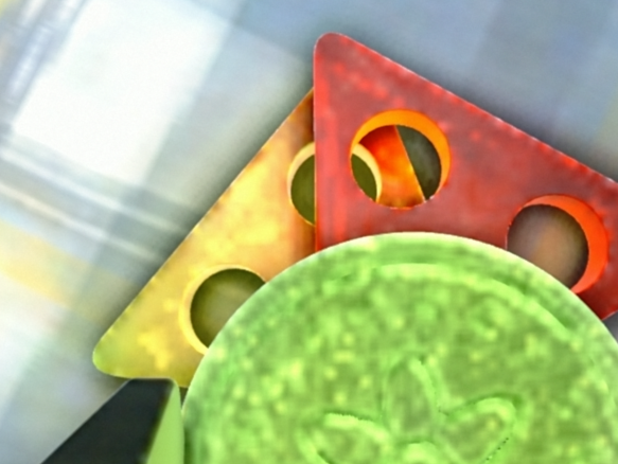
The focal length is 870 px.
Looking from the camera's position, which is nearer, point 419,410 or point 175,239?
point 419,410

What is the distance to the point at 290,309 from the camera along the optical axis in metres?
0.082

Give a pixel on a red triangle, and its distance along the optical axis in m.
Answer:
[469, 204], 0.105 m

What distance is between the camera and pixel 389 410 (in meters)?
0.080

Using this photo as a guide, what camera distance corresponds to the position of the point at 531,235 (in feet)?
0.394

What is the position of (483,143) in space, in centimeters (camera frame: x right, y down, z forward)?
(2.1, -1.1, 10.6)

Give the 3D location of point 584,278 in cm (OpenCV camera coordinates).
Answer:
(3.5, 0.6, 11.0)

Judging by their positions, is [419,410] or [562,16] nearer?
[419,410]

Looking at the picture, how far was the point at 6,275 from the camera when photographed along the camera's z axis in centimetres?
12.2

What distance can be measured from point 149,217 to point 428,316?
5.4 centimetres

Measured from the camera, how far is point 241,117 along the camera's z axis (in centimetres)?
12.3

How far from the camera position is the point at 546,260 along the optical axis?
120 mm

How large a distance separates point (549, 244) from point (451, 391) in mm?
46

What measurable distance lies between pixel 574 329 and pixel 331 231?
1.33 inches

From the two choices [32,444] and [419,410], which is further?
[32,444]

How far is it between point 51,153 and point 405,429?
0.227 feet

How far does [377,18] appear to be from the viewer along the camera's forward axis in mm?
125

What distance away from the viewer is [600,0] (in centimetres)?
12.4
